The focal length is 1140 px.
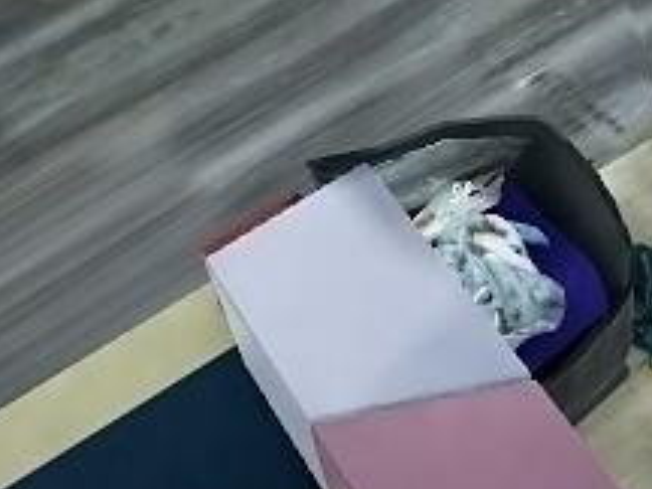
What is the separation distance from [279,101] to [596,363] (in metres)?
1.672

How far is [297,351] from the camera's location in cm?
110.3

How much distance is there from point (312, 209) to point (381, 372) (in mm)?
188

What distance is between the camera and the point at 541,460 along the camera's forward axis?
103.6 centimetres

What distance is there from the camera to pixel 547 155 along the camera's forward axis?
1599 millimetres

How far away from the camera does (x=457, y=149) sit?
1573 mm

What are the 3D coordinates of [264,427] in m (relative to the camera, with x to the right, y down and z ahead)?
(-0.074, 0.213, 1.362)

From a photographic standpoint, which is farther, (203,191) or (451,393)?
(203,191)

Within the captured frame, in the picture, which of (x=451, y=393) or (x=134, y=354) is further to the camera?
(x=134, y=354)

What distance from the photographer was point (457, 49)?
3015 millimetres

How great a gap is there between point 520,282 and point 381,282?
1.287 feet

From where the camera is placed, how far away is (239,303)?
44.54 inches

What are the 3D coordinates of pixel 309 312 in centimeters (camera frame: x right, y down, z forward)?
(-1.7, 6.5, 112.0)

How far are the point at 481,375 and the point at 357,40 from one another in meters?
2.101

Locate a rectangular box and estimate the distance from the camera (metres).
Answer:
(384, 312), 1.112 metres

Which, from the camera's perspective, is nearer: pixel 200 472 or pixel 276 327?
pixel 276 327

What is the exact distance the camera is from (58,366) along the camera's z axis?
108.46 inches

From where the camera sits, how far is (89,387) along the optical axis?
140.0 centimetres
